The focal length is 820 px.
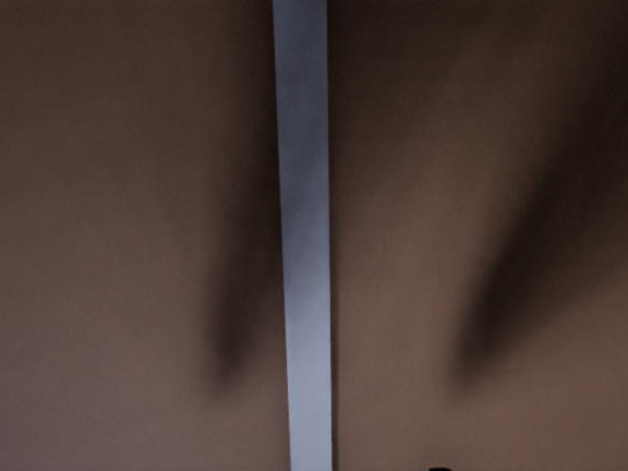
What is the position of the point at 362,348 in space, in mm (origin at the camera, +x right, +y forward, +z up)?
(7, 115, -16)

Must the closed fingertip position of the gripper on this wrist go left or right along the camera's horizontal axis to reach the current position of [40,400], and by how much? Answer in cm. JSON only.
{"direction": "left", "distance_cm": 3.7}

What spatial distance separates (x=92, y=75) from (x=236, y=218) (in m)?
0.02

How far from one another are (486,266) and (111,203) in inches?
1.95

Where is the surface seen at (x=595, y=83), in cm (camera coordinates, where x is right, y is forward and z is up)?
(3.4, 9.8, 1.8)

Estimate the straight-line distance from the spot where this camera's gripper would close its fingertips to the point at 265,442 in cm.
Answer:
1.6

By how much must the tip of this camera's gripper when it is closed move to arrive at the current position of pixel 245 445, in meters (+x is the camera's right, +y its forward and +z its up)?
(-0.009, 0.014, 0.004)

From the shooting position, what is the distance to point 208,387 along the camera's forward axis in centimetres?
11.7

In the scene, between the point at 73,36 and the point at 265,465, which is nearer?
the point at 73,36

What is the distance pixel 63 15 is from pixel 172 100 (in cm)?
1.5

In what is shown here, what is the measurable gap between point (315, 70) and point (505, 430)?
0.06m

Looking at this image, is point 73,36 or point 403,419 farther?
point 403,419

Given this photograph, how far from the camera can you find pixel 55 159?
0.334ft

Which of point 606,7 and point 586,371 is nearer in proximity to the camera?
point 606,7

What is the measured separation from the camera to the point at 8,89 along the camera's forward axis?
3.86 inches

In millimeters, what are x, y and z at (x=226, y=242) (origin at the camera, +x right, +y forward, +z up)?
(-11, 107, -1)

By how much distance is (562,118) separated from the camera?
0.10 metres

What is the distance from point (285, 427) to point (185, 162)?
0.141 feet

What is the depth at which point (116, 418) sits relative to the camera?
0.391ft

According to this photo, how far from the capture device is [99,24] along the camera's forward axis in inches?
3.73

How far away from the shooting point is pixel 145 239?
0.11m

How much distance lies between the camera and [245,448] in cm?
12.2

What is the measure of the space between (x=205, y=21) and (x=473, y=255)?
45 mm

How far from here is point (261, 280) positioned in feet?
0.36
